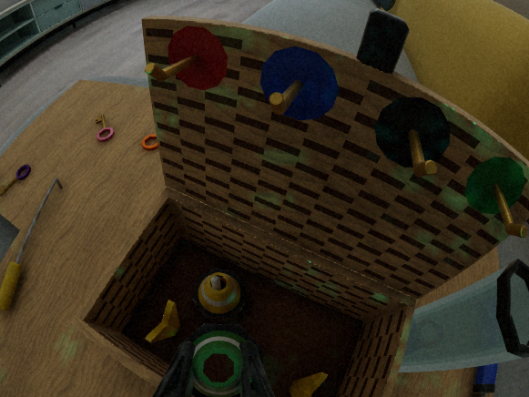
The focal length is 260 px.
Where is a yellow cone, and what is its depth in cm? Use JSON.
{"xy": [214, 305], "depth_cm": 15.0}
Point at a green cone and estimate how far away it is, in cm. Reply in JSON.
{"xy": [220, 342], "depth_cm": 7.7}
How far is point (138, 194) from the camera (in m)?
0.232
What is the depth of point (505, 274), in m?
0.057
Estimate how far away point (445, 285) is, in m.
0.184
